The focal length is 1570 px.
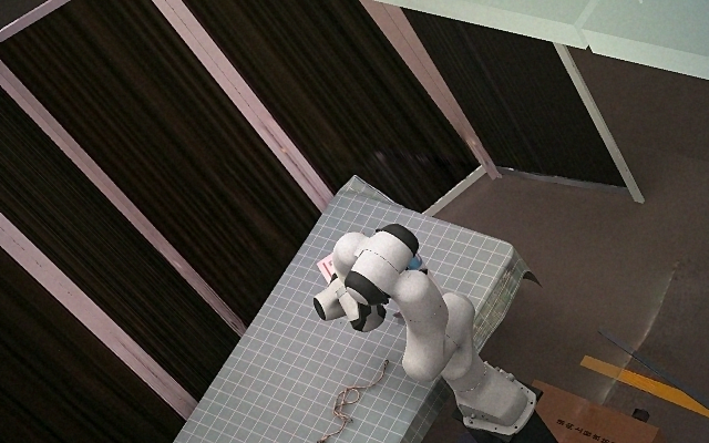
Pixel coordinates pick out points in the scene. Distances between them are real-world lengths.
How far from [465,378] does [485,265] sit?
0.54 meters

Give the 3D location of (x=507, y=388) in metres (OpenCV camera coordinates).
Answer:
(0.410, 0.445, 4.205)

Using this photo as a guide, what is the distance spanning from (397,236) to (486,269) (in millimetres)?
803

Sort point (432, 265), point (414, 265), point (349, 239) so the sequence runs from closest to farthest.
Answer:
point (349, 239) → point (414, 265) → point (432, 265)

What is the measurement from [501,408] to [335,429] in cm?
54.3

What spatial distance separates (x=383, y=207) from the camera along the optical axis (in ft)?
16.04

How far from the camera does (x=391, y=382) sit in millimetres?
4491

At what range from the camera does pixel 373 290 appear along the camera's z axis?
149.57 inches

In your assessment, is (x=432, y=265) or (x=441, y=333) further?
(x=432, y=265)

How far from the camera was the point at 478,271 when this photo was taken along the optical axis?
4585mm

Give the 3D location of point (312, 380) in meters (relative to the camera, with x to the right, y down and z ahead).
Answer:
(-0.122, 0.466, 4.620)

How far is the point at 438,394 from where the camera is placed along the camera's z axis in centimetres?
444.2

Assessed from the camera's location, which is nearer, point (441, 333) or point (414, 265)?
point (441, 333)

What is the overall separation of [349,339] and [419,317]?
804 mm

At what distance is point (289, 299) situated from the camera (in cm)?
484.1

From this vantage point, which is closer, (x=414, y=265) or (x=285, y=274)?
(x=414, y=265)

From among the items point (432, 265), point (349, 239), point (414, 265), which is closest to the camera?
point (349, 239)

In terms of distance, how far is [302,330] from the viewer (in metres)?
4.75

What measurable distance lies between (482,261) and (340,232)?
0.53 metres

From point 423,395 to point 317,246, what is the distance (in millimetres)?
719

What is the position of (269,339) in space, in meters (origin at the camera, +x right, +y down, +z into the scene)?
(-0.257, 0.358, 4.783)

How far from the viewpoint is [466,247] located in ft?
15.27

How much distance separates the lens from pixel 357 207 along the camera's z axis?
493.9 centimetres
